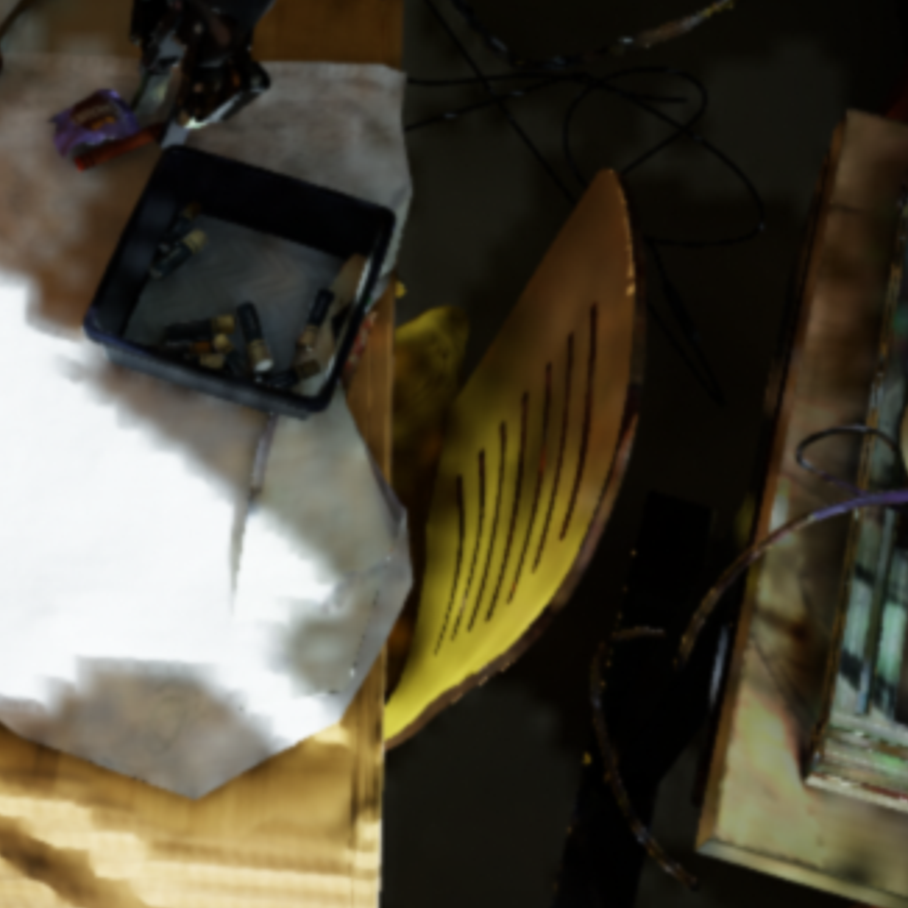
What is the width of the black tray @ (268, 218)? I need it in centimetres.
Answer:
17 cm
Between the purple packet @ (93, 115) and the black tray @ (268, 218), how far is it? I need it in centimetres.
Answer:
15 cm
